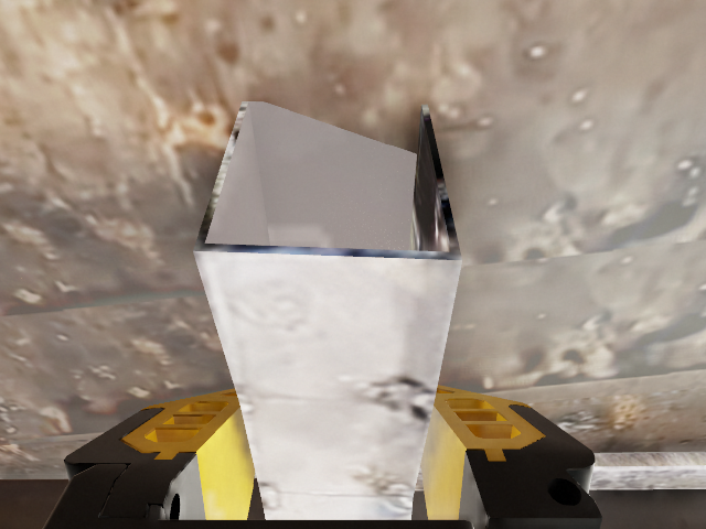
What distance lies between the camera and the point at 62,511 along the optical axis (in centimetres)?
8.7

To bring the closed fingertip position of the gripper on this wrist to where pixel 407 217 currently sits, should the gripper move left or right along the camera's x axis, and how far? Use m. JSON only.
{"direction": "right", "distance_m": 0.020}

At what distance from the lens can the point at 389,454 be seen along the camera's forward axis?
0.456 ft

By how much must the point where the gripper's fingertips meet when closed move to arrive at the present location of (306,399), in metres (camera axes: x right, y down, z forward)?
(-0.007, -0.013, -0.047)

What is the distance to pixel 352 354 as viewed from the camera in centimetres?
11.0

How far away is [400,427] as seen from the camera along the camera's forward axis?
0.426ft

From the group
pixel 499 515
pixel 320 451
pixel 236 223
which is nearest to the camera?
pixel 499 515

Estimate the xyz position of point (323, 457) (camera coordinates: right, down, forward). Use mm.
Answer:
(-8, 52, 141)

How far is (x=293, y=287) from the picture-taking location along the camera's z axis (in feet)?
0.316

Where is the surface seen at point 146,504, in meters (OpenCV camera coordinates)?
(-0.034, 0.040, 0.088)

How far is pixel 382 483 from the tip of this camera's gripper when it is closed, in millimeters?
29

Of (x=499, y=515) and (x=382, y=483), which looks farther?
(x=382, y=483)

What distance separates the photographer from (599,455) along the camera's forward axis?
0.761ft

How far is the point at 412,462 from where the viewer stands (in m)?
0.142

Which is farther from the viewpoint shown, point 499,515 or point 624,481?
point 624,481

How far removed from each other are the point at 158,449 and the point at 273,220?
0.233 feet

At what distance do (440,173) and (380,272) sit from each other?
2.9cm

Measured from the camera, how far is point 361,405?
0.124 m

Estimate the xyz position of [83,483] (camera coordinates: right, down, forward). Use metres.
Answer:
(-0.047, 0.038, 0.092)

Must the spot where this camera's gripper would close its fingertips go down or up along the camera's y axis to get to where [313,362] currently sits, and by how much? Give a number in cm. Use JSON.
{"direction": "up", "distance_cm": 2.4}

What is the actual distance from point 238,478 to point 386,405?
0.047 meters

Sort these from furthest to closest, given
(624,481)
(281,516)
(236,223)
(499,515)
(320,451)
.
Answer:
(624,481)
(281,516)
(320,451)
(236,223)
(499,515)

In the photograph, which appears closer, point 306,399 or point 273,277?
point 273,277

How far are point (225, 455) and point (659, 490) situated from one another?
21.2 cm

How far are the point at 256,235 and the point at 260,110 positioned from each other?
0.032 meters

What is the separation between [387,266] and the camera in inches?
3.61
